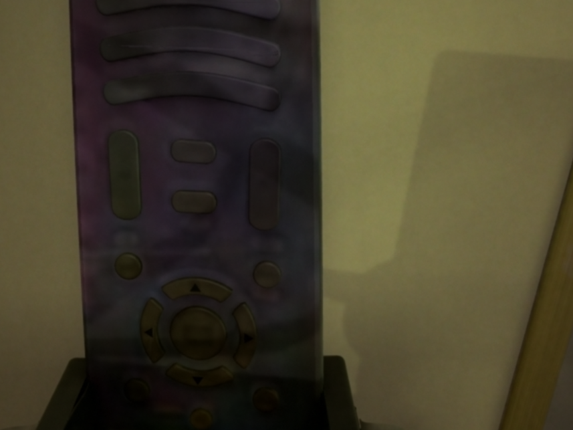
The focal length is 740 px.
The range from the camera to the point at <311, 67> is 0.147 m.
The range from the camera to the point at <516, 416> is 0.201 m.
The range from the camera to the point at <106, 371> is 0.171 m.
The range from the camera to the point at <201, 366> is 0.168 m.
